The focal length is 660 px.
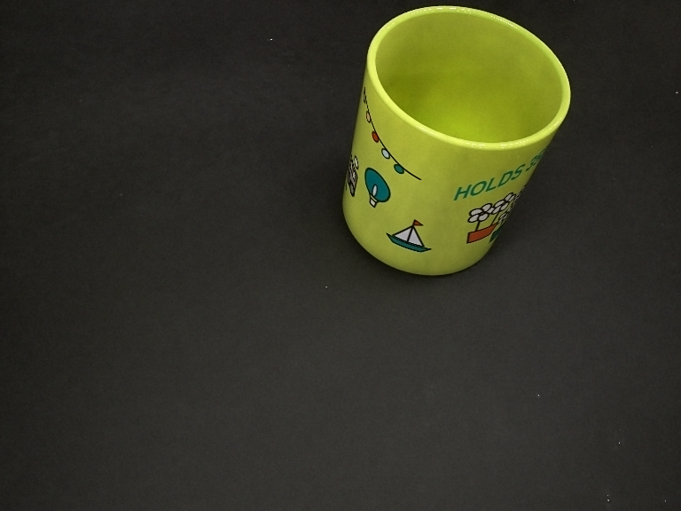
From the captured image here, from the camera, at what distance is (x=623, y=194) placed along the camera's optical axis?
14.82 inches

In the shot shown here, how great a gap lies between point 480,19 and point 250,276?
0.519 feet

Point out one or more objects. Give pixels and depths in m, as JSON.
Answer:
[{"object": "yellow green cup", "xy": [462, 148], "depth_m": 0.251}]

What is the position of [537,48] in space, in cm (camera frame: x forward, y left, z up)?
(29.0, -8.6, 9.1)

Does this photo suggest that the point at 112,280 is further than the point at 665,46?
No

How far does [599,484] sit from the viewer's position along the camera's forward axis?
0.282m

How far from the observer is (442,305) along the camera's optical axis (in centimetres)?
32.2

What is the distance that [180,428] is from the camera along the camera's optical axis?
0.274 m

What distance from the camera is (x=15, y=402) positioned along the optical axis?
27.2 centimetres

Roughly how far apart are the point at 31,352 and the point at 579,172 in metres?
0.301

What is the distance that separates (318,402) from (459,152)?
4.79 inches

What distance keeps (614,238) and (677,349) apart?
0.067 meters

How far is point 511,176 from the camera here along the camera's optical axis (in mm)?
271

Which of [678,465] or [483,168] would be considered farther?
[678,465]

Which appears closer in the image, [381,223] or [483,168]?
[483,168]

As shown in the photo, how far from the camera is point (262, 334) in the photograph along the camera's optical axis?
0.989 ft

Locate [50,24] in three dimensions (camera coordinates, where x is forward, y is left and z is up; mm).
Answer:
(397, 174, 139)

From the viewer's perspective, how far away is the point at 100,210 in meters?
0.328
